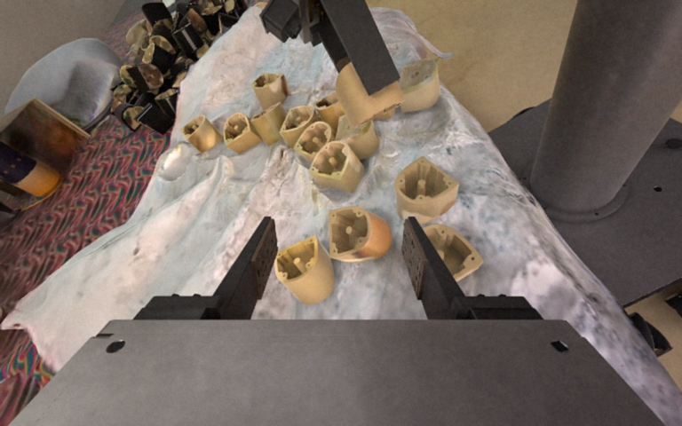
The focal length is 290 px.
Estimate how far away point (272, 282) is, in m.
0.31
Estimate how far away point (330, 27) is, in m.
0.26
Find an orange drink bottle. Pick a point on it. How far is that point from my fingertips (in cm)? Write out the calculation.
Where the fingertips would meet: at (339, 235), depth ≈ 18.5 cm
Orange drink bottle: at (25, 178), depth ≈ 60.2 cm
Ahead = object depth - fingertip depth = 60.2 - 18.5 = 41.7 cm
Right of the fingertips ≈ -64.4 cm
Down from the fingertips ≈ -8.4 cm
Total distance = sqrt(ahead^2 + right^2 + down^2) = sqrt(41.7^2 + (-64.4)^2 + (-8.4)^2) = 77.2 cm
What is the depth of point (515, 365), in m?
0.08
